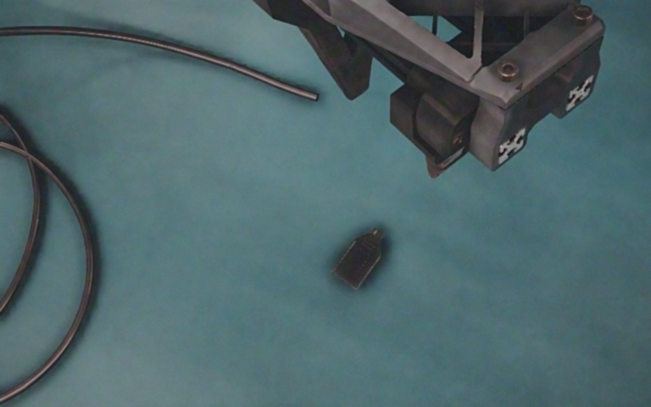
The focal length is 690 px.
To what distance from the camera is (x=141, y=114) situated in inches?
17.04

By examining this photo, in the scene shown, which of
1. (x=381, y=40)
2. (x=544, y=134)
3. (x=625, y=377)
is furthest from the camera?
(x=544, y=134)

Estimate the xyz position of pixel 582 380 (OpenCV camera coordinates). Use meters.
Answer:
(0.141, 0.097, 0.381)

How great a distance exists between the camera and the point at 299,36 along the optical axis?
43.4 cm

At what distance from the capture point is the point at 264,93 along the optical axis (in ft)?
1.41

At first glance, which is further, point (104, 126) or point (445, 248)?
point (104, 126)

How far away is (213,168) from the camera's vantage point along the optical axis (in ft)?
1.39

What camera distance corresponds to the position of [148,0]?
1.468ft

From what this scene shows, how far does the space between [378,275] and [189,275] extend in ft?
0.37

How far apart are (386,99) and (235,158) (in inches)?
3.89

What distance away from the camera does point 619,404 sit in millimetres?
377

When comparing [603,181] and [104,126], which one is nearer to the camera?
[603,181]

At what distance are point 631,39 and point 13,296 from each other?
39.9cm

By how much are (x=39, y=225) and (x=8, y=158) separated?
0.166ft

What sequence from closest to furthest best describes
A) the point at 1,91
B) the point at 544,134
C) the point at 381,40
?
the point at 381,40
the point at 544,134
the point at 1,91

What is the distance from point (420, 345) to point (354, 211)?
0.09 meters

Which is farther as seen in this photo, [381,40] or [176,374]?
[176,374]

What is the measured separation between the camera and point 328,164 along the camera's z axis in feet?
1.37

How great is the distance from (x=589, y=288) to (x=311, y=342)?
159mm

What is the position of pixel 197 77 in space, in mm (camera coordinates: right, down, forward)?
(-80, -79, 434)

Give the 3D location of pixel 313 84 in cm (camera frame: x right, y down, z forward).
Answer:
(-0.8, -7.3, 42.7)

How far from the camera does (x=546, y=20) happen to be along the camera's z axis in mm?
225

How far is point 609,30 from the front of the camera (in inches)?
16.41
